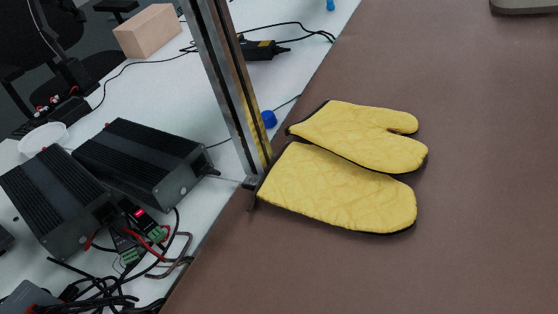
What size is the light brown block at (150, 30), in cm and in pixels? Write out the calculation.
Physical size ≈ 19.7 cm
Edges: (122, 49), (176, 13)
Size in the image = √((176 − 122)² + (49 − 13)²) = 65 px
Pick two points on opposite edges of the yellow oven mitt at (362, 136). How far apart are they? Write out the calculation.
Physical size ≈ 21.9 cm
Edges: (295, 123), (427, 149)
Size in the image = √((427 − 295)² + (149 − 123)²) = 135 px
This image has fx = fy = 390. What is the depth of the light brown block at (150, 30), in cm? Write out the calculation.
Depth = focal length × physical size ÷ size in the image = 390 × 19.7 ÷ 65 = 118.2 cm
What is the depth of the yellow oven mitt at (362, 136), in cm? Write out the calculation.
Depth = focal length × physical size ÷ size in the image = 390 × 21.9 ÷ 135 = 63.3 cm
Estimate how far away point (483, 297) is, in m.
0.417
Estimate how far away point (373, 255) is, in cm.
48.3
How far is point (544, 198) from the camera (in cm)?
48.9
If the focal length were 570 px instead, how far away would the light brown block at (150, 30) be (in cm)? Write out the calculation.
Depth = focal length × physical size ÷ size in the image = 570 × 19.7 ÷ 65 = 172.8 cm
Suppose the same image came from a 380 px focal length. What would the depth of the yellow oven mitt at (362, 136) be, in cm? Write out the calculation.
Depth = focal length × physical size ÷ size in the image = 380 × 21.9 ÷ 135 = 61.6 cm
